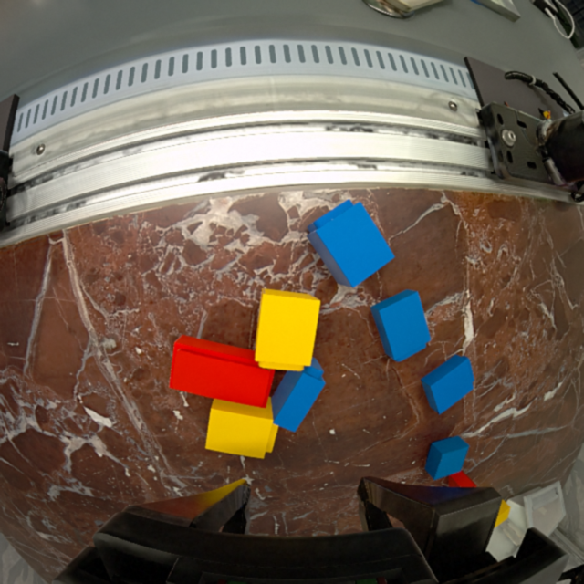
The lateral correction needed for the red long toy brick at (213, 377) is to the left.
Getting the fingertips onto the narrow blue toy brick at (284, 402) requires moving 1.1 centimetres left, 3.5 centimetres up and 4.5 centimetres forward.
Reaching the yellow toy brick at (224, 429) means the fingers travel 4.8 centimetres left, 1.6 centimetres up and 4.3 centimetres forward.
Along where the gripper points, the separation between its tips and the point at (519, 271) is 8.2 centimetres.
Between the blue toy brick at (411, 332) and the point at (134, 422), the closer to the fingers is the blue toy brick at (411, 332).
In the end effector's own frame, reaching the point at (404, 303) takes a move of 6.9 centimetres right, 9.5 centimetres up and 5.5 centimetres forward.
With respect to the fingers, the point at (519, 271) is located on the right.
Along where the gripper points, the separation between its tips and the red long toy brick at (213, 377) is 4.3 centimetres.
